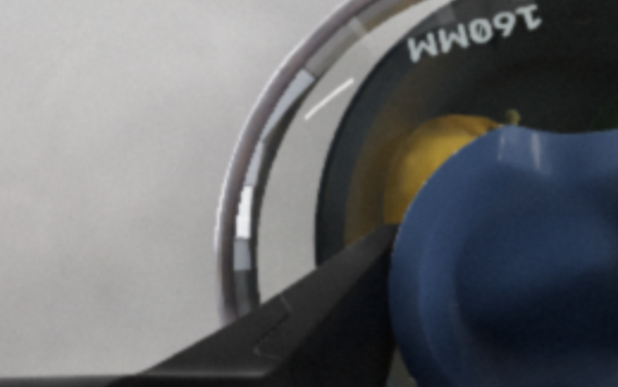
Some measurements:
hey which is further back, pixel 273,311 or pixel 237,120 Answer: pixel 237,120
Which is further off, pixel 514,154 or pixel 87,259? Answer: pixel 87,259
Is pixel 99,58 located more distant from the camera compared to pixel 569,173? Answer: yep
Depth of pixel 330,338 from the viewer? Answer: approximately 7.1 cm
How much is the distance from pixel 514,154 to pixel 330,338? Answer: approximately 4.4 cm
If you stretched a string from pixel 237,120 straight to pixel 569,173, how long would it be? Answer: approximately 20.5 cm
